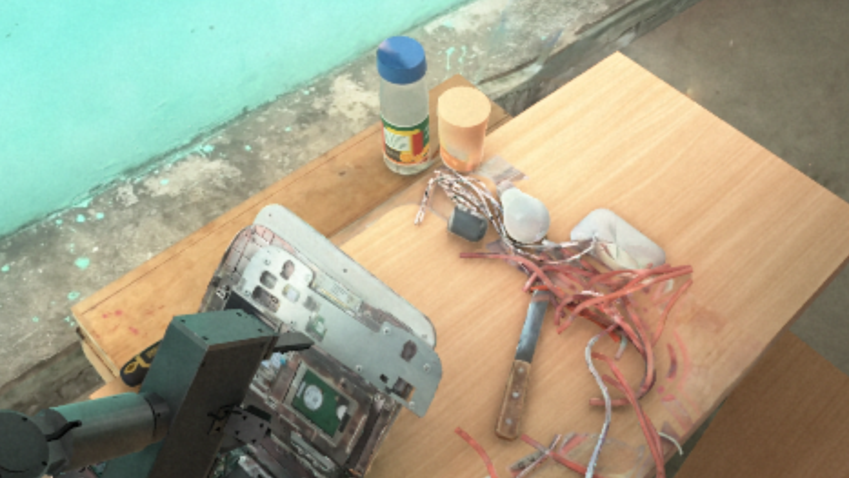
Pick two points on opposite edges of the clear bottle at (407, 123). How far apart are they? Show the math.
Actual size ~ 8.2 cm
Opposite edges: (381, 126), (428, 122)
Size in the image = sqrt((428 - 381)**2 + (126 - 122)**2) = 47 px
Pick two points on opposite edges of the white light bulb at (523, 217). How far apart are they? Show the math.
Actual size ~ 7.2 cm
Opposite edges: (502, 203), (547, 233)
Size in the image = sqrt((547 - 502)**2 + (233 - 203)**2) = 54 px
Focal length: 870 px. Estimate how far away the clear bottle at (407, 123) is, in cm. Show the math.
Depth = focal length * actual size / size in the image = 870 * 8.2 / 47 = 151.8 cm
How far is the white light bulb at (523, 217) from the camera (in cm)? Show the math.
Depth = focal length * actual size / size in the image = 870 * 7.2 / 54 = 116.0 cm
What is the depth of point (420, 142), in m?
1.55
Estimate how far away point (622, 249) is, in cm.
111.1
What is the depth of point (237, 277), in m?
0.94
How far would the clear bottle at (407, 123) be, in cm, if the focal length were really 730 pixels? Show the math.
Depth = focal length * actual size / size in the image = 730 * 8.2 / 47 = 127.4 cm
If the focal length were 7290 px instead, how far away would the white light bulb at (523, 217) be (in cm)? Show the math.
Depth = focal length * actual size / size in the image = 7290 * 7.2 / 54 = 972.0 cm
